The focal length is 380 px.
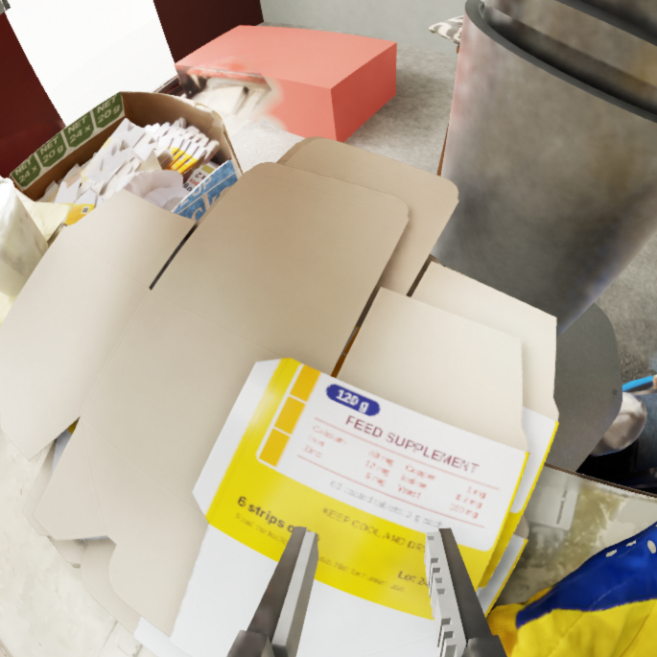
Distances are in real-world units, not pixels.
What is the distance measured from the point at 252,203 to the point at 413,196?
8.6 cm

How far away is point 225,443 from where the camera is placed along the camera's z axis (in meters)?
0.135

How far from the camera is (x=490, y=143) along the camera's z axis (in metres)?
0.149

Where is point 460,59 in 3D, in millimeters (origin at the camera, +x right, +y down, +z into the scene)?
(63, -134, 146)

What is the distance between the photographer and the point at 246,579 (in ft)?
0.384

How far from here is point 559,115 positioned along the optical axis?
0.352 ft

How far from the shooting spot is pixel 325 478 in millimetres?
128

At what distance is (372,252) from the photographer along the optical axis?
0.550 ft

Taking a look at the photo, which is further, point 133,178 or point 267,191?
point 133,178

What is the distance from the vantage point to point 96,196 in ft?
2.166

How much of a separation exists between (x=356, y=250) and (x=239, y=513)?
0.399ft

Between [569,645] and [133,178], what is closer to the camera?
[569,645]

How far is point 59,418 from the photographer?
0.153 m

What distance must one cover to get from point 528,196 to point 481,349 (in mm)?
79

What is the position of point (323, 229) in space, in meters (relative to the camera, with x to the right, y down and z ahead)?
(-0.003, -0.047, 0.177)

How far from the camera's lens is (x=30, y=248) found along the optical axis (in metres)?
0.197

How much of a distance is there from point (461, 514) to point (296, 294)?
0.110m

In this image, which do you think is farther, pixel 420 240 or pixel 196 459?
pixel 420 240

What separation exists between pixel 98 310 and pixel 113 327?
15mm

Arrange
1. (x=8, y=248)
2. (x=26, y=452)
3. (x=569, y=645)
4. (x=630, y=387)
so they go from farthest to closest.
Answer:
(x=630, y=387)
(x=8, y=248)
(x=26, y=452)
(x=569, y=645)

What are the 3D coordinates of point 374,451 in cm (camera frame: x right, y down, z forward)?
(1.5, 4.4, 12.9)

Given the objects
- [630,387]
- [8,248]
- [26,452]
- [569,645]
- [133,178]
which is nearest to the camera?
[569,645]

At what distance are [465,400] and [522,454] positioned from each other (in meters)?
0.031
